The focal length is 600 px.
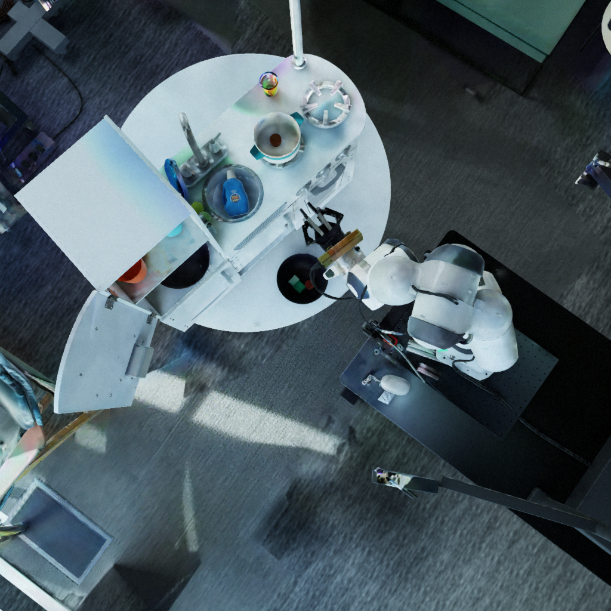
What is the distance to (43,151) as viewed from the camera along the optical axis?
2.862 metres

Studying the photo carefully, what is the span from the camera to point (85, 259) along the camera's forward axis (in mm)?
1231

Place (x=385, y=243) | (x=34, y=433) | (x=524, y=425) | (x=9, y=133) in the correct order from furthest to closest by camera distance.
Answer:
(x=9, y=133)
(x=34, y=433)
(x=524, y=425)
(x=385, y=243)

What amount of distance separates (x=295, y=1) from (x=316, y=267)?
639 mm

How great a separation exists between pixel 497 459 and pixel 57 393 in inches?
49.92

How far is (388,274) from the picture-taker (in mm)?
1238

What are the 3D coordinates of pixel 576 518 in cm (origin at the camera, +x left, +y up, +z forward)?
(-62.3, -49.1, 139.2)

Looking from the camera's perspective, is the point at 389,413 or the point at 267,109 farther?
the point at 389,413

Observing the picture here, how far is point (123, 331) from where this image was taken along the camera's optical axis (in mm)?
1425

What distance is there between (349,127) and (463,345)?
2.198ft

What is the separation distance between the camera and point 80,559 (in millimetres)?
2640

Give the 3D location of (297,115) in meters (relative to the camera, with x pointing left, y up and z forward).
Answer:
(0.021, 0.495, 1.574)

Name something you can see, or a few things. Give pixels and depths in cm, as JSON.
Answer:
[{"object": "small cup", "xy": [271, 85], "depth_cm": 167.1}, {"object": "white mouse", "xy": [398, 388], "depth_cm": 181.6}, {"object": "white pot", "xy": [278, 120], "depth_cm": 161.0}]

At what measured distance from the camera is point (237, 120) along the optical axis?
1.662m

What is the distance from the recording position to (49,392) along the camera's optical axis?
2.572 meters

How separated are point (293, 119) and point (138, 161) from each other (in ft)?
1.575

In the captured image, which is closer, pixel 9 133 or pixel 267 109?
pixel 267 109

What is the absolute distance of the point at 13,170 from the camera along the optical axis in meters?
2.856
